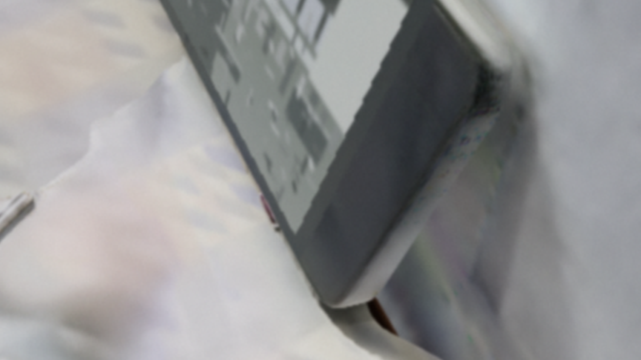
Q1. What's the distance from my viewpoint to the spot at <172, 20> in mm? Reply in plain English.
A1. The image puts the spot at <172, 20> at a depth of 209 mm.

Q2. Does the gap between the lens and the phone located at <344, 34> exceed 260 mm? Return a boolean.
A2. False

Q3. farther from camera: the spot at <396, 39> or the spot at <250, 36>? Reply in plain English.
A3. From the camera's viewpoint, the farther of the spot at <396, 39> and the spot at <250, 36> is the spot at <250, 36>.

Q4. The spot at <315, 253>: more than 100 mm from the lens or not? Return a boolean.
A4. True

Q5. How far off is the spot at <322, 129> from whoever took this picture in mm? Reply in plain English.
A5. In this image, the depth of the spot at <322, 129> is roughly 156 mm.

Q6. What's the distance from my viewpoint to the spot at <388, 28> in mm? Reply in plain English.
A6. The spot at <388, 28> has a depth from the camera of 135 mm.

